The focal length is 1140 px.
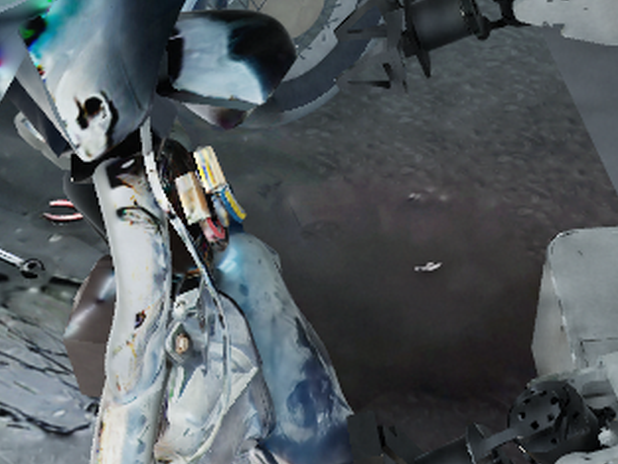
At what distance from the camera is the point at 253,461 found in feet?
3.671

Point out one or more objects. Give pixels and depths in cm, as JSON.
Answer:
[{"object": "wiring connector", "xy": [192, 180], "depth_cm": 84.4}, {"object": "cable", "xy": [198, 255], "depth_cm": 85.0}]

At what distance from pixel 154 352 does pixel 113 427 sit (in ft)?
0.221

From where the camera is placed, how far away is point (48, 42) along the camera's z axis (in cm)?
60.8

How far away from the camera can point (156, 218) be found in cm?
83.5

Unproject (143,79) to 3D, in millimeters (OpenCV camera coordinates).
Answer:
(-102, -93, 706)

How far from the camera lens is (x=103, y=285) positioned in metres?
0.929

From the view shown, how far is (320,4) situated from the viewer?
1990mm

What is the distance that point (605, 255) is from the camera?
1483mm

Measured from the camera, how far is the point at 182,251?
0.888 m

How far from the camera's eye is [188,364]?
3.010 ft

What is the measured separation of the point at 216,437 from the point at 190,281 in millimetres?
140

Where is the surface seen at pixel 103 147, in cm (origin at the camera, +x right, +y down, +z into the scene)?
(-12.9, -5.3, 71.5)
